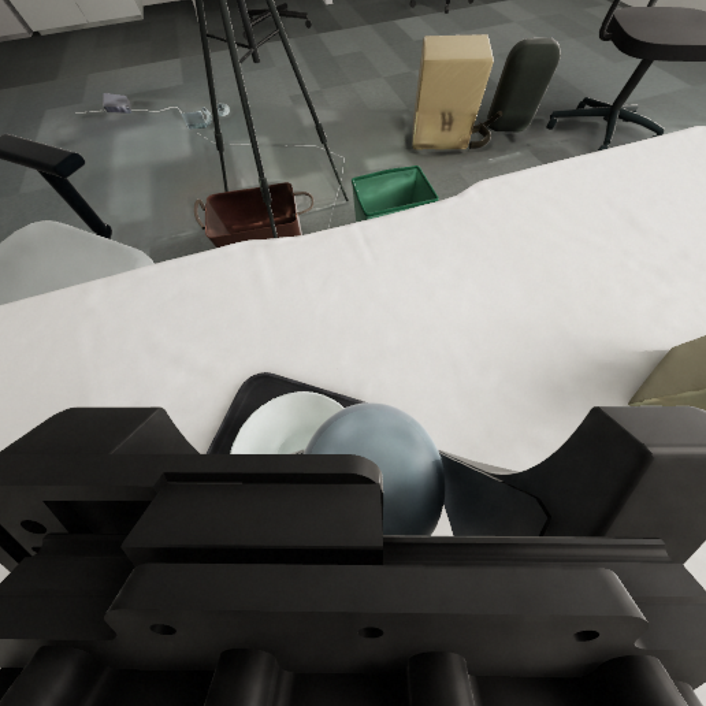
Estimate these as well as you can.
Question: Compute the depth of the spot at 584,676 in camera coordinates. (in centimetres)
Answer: I'd say 3.2 centimetres.

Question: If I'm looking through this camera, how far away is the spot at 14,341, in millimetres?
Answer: The depth is 384 millimetres.

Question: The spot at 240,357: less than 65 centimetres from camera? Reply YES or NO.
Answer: YES

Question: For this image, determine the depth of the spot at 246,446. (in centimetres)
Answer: It's 26.8 centimetres away.

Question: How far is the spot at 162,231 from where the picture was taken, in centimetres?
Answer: Depth: 146.7 centimetres.

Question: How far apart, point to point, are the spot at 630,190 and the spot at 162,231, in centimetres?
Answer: About 184.7 centimetres.

